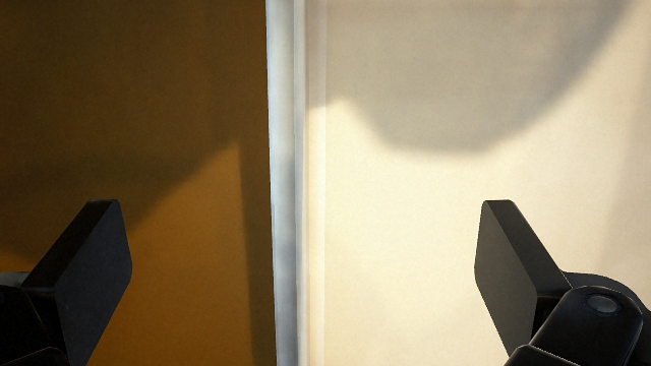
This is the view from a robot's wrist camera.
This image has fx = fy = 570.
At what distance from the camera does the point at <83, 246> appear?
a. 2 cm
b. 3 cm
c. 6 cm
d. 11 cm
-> d
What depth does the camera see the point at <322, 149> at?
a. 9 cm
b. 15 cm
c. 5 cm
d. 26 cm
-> d
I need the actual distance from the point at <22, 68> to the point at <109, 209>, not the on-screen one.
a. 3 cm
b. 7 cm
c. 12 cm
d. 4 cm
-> c
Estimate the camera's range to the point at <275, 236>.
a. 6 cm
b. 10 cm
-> b
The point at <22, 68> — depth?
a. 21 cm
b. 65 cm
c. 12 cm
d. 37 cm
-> a
